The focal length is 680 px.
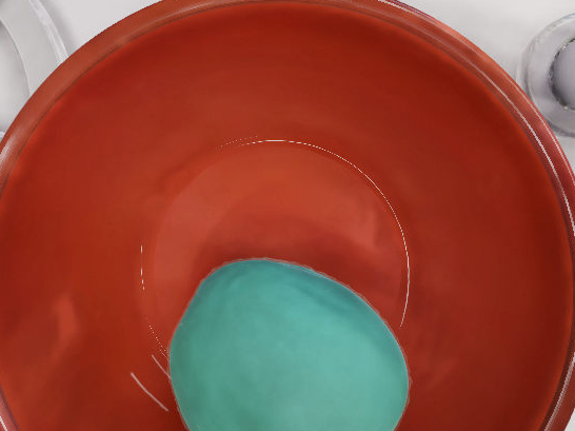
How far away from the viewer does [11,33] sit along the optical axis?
230mm

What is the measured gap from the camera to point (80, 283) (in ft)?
0.669

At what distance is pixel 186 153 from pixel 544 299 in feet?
0.368

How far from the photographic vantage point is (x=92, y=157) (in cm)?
19.3

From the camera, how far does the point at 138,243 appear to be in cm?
21.8

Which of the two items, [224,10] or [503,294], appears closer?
[224,10]

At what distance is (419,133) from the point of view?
0.201m

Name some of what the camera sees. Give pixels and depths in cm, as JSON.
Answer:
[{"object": "green ball", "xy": [294, 405], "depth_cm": 16.5}]

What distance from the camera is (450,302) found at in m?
0.213

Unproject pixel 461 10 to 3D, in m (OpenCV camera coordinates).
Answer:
(0.062, -0.073, 0.244)

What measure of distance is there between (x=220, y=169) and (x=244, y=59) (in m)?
0.041

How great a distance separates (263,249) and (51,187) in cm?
7.0

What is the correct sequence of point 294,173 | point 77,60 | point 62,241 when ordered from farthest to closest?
point 294,173 > point 62,241 > point 77,60

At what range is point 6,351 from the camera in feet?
0.582

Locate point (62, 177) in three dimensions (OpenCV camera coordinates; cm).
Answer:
(-6.2, -1.1, 18.8)

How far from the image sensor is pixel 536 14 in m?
0.245
